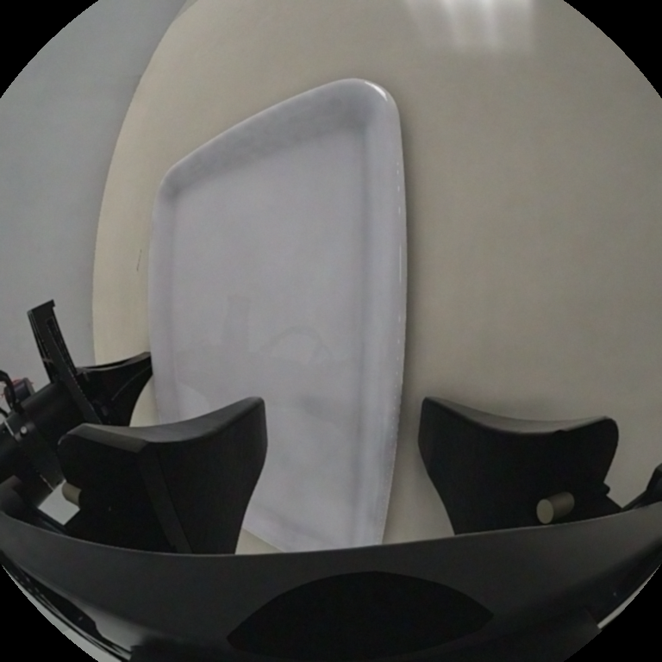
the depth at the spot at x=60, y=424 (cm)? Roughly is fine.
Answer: I'd say 11 cm.
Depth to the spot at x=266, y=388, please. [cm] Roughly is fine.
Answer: Roughly 14 cm from the viewpoint.
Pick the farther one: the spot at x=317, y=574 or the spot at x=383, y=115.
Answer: The spot at x=383, y=115 is the more distant one.
